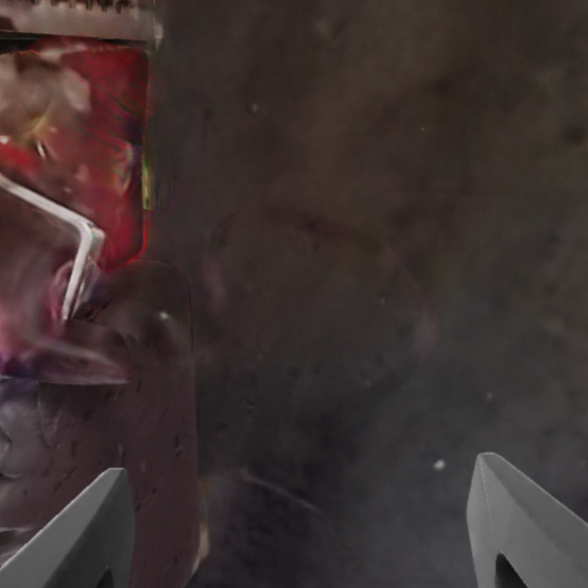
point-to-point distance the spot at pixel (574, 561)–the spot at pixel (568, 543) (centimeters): 0.4
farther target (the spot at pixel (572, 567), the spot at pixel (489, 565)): spot at pixel (489, 565)
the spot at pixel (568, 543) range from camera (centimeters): 7.6
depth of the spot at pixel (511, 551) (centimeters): 9.0
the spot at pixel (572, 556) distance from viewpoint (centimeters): 7.4
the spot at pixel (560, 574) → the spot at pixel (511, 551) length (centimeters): 1.5
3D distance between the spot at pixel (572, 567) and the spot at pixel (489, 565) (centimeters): 2.8
